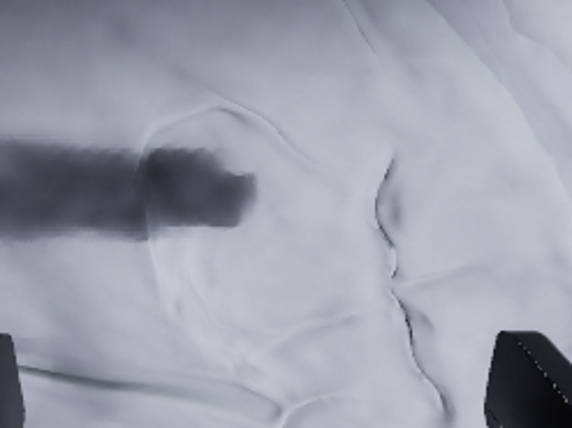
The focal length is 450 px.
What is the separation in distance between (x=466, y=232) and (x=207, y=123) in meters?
0.087

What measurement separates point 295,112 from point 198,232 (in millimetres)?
57

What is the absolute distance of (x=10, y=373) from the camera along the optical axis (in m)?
0.081

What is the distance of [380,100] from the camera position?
0.391 ft

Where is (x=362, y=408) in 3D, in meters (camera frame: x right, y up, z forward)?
(0.032, -0.084, 0.221)

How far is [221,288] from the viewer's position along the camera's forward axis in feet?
0.559

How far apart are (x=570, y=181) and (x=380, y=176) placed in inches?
2.37

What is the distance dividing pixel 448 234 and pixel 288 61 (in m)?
0.077

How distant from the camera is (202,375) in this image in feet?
0.683

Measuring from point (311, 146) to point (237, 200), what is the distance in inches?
1.22

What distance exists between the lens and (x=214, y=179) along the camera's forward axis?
14.0 centimetres

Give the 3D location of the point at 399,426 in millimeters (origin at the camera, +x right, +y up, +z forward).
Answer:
(50, -96, 233)

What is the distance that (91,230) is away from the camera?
14.5cm

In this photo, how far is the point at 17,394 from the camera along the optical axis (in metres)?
0.084

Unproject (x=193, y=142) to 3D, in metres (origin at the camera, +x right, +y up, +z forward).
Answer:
(-0.028, 0.022, 0.132)

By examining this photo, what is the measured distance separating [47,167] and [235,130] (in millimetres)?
57

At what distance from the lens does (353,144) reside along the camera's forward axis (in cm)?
12.9

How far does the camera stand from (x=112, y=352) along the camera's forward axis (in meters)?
0.193
